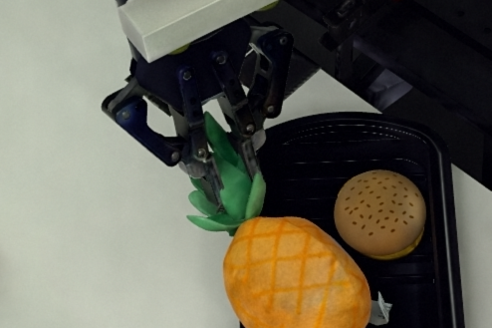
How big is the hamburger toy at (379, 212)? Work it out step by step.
Physical size ≈ 6.5 cm
Edges: (348, 244), (411, 181)
Size in pixels = √((411 − 348)² + (244 − 181)²) = 89 px
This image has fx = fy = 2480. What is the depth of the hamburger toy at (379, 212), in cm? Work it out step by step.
Depth = focal length × physical size / size in pixels = 2480 × 6.5 / 89 = 181.1 cm
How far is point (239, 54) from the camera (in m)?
1.614
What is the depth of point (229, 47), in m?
1.609
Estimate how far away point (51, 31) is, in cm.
190.1
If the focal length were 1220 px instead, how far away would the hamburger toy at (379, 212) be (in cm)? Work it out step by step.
Depth = focal length × physical size / size in pixels = 1220 × 6.5 / 89 = 89.1 cm
